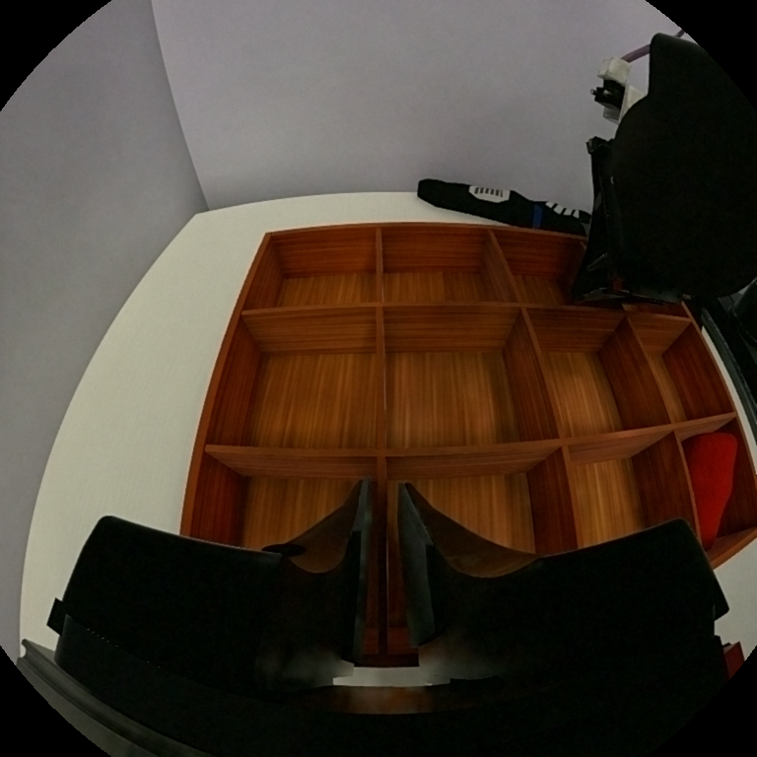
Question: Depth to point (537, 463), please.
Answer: 150 millimetres

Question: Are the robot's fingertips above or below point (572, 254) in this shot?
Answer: below

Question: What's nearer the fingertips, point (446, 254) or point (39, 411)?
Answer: point (446, 254)

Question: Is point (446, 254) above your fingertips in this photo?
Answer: yes

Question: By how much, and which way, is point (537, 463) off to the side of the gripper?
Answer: right 81 millimetres

